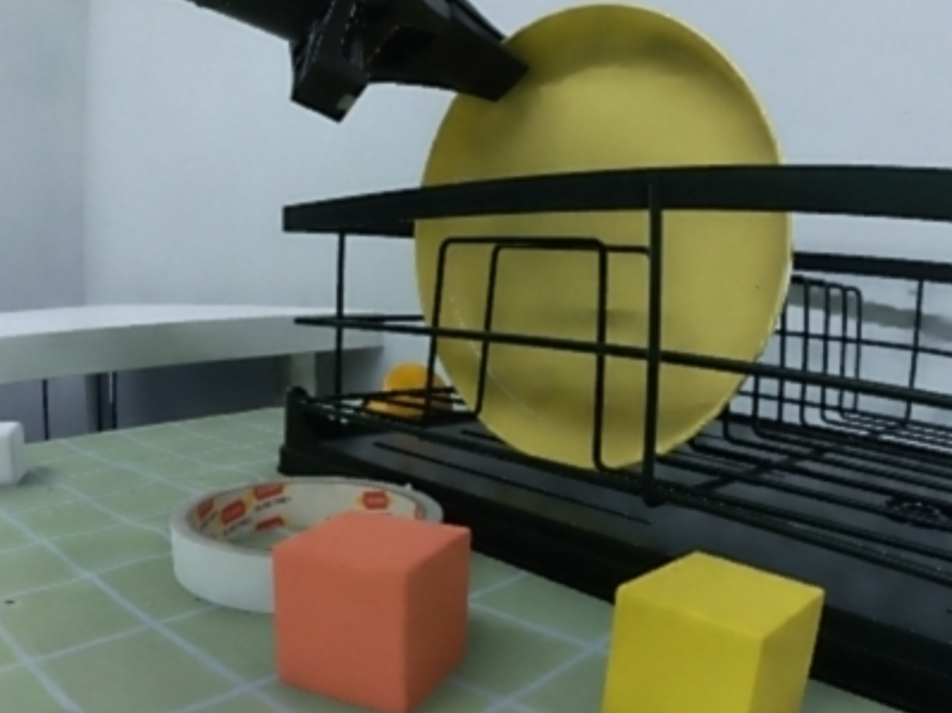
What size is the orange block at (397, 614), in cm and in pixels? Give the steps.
True span ≈ 4.8 cm
Edges: (274, 609), (467, 617)
Span in the image = sqrt((467 - 274)^2 + (617 - 609)^2) = 193 px
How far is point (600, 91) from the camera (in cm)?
28.5
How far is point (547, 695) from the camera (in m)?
0.183
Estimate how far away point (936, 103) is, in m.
0.366
